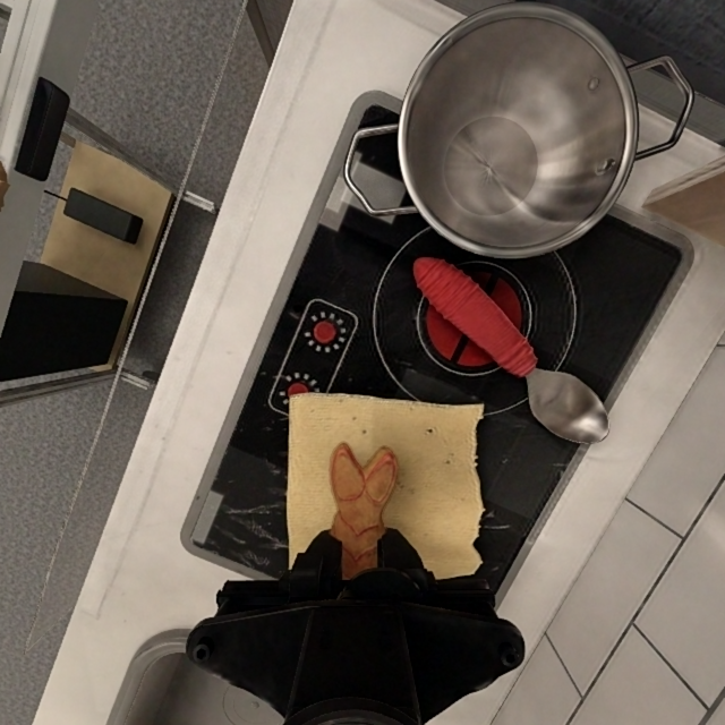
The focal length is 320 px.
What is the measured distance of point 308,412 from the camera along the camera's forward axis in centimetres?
17.7

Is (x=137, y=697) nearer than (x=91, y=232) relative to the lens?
Yes

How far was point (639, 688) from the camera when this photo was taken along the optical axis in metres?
0.148

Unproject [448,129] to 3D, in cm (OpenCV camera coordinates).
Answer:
(4.2, -11.5, 16.0)

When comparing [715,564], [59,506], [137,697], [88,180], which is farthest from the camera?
[59,506]

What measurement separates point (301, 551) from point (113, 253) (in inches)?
32.28

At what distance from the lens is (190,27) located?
0.736m

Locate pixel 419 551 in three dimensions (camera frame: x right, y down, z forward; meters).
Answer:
(0.033, 0.108, 0.186)

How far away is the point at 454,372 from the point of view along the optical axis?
0.179 metres

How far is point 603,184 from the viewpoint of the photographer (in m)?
0.144

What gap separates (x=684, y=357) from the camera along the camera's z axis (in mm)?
180

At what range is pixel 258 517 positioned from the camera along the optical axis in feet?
0.630

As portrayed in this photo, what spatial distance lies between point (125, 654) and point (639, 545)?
1.043ft

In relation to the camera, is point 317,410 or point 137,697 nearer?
point 317,410

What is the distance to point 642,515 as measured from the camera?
0.177 meters

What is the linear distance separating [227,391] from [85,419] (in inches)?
37.52

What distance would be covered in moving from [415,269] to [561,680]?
0.242 m
